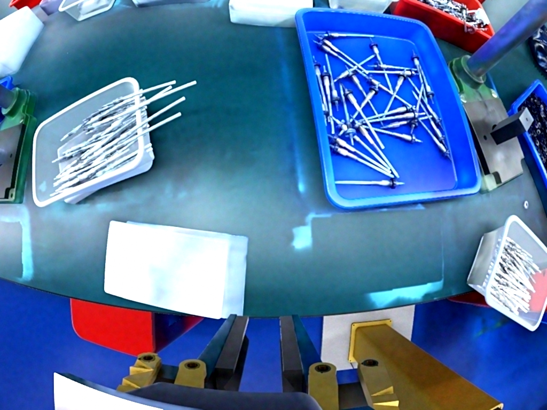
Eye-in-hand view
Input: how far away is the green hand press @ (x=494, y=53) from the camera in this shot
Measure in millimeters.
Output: 224 mm
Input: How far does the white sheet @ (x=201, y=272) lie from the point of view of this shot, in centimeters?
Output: 28.8 cm
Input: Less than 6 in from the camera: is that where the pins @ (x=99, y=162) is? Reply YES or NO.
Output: NO
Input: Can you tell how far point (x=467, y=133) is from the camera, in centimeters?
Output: 27.6 cm
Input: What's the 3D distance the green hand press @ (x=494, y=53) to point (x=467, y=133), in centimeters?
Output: 13.7 cm
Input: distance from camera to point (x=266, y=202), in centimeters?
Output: 30.6 cm
